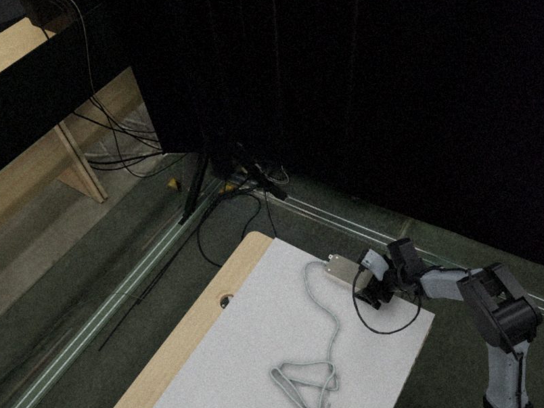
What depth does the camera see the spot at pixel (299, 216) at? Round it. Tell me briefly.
2.3 m or so.
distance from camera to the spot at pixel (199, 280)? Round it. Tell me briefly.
2.1 m or so.
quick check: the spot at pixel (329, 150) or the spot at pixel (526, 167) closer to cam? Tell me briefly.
That's the spot at pixel (526, 167).
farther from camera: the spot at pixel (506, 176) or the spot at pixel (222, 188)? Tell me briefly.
Farther: the spot at pixel (222, 188)
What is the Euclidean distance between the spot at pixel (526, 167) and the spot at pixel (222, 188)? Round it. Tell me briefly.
About 1.4 m, straight-line.
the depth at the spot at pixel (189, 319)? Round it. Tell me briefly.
Approximately 1.3 m.
